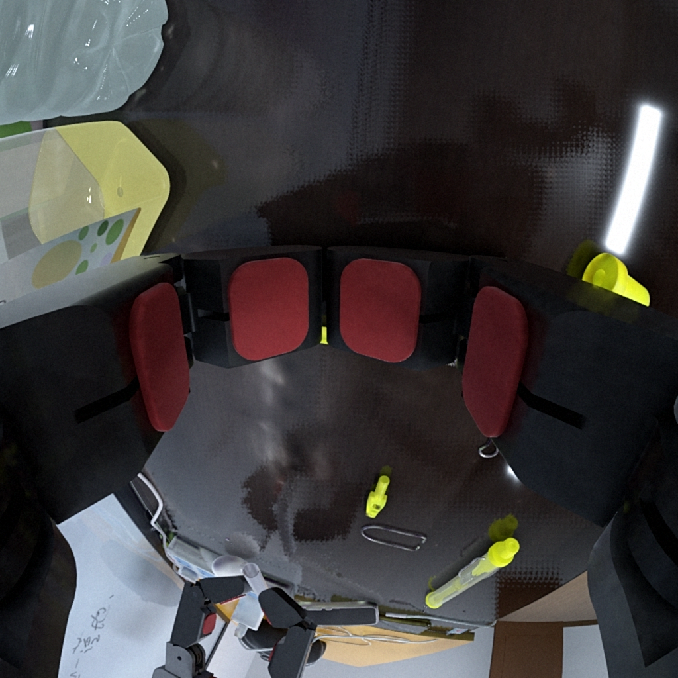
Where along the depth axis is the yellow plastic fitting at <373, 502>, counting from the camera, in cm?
22.5 centimetres
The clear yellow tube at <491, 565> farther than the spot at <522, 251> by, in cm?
9.5 centimetres
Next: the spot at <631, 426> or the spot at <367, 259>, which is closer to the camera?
the spot at <631, 426>
